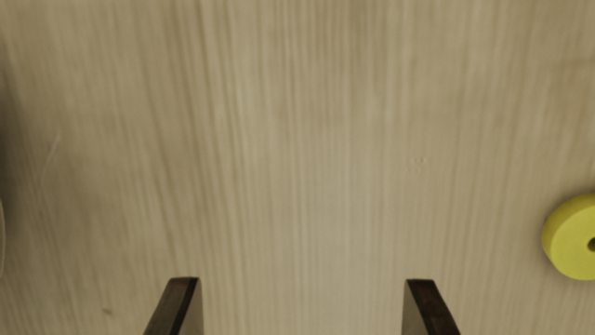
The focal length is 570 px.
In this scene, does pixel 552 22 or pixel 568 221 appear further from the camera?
pixel 568 221

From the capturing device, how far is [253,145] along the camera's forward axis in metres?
0.218

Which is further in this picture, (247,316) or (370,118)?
(247,316)

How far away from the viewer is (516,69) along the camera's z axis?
0.205 m

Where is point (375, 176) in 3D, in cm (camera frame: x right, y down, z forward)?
(3.1, 0.3, 22.4)

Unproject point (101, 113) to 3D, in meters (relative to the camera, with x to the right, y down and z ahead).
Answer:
(-0.073, -0.020, 0.212)

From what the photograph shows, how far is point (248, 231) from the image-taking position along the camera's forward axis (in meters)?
0.235

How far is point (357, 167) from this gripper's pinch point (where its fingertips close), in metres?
0.090

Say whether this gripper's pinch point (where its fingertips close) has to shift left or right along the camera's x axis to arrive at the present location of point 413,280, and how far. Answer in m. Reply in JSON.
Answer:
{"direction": "right", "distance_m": 0.026}

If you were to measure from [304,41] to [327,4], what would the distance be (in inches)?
0.59

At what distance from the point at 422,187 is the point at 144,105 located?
0.112 meters

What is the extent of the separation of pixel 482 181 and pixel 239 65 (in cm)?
10.6

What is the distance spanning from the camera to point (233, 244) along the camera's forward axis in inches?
9.36

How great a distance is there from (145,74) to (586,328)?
221mm

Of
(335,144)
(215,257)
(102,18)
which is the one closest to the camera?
(102,18)

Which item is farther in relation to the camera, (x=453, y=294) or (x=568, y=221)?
(x=453, y=294)

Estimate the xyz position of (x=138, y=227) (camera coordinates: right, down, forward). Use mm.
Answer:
(-66, 25, 234)

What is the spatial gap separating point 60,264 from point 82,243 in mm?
15

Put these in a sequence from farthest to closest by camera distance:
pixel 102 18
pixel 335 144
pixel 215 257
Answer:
pixel 215 257 > pixel 335 144 > pixel 102 18

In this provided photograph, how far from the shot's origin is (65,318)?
0.255m

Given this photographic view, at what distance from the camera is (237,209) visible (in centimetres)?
23.0

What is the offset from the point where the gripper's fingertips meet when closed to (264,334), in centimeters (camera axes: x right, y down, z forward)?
(-1.6, 4.1, 11.6)

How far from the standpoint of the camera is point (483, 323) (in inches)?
10.11

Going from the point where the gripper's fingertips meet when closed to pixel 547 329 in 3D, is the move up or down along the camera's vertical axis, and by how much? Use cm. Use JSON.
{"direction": "down", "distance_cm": 3.9}

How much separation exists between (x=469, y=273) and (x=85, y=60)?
177 mm

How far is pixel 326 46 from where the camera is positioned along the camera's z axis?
201 mm

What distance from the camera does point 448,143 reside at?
218mm
